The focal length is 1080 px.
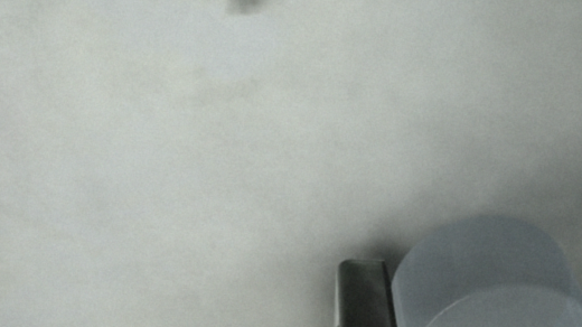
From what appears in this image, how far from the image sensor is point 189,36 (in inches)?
6.07

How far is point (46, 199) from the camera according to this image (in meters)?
0.17

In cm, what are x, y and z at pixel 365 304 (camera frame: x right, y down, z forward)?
(1.0, 1.9, 15.0)

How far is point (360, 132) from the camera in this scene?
6.42 inches

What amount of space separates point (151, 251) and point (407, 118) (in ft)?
0.15

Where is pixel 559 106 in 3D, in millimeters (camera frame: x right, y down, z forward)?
(40, -8, 163)

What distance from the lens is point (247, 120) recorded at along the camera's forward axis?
0.16 metres

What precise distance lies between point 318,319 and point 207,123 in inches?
1.59

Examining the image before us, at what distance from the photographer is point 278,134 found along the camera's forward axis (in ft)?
0.53

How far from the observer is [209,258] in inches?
6.80

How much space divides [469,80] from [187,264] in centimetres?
5.3

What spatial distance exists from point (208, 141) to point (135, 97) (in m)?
0.01

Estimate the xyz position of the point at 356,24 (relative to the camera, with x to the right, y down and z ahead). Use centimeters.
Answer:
(0.9, -2.0, 15.5)

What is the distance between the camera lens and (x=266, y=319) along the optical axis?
17.9 cm

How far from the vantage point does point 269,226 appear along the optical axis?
0.559 ft

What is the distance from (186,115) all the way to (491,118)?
4.6 cm

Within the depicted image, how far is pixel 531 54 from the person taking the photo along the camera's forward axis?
0.16 metres

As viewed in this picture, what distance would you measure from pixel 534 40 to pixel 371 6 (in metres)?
0.03
